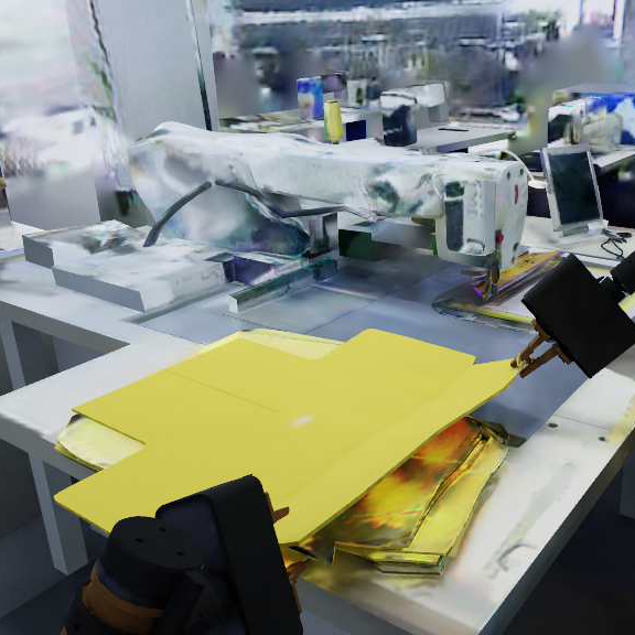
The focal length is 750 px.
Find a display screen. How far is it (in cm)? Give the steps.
Position in the image: (568, 180)
Edges: (566, 145), (581, 233)
Apparent size = sqrt((581 - 566)^2 + (233 - 145)^2) = 89 px
Real size: about 22.9 cm
Depth = focal length * real size / apparent size = 750 * 22.9 / 89 = 193.0 cm
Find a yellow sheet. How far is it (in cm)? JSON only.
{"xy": [318, 460], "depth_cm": 89.3}
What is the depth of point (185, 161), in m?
1.701
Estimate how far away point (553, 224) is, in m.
1.879
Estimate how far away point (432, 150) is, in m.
1.454
